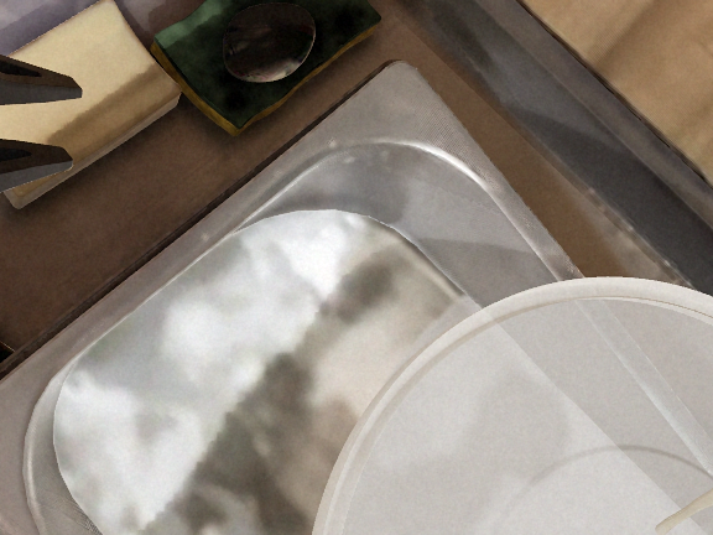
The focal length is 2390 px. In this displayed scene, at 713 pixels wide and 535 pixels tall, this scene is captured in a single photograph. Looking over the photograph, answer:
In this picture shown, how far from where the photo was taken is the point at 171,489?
3.478ft

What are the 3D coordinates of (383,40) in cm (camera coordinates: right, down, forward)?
(1.4, -11.6, 121.6)

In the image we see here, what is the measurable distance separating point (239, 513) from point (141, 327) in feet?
0.31

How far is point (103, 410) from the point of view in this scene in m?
1.06

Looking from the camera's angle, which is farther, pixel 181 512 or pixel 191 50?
pixel 191 50

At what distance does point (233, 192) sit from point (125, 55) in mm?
151

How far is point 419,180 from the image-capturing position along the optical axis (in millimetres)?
1081

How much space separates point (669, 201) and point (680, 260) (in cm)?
3.2

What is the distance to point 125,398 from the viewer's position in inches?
41.93

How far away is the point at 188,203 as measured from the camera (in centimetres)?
116.9

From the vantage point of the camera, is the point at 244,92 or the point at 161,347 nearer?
the point at 161,347

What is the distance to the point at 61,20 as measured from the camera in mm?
1184

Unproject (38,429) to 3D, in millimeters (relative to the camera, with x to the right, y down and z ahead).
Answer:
(-135, 69, 1011)

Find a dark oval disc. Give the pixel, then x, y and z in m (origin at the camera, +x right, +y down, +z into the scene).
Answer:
[251,57], at (-0.051, -0.102, 1.160)

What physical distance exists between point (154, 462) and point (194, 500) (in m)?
0.03

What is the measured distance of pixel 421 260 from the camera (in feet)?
3.62

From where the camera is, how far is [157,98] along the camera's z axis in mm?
1156

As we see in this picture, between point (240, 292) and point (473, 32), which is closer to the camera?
point (240, 292)
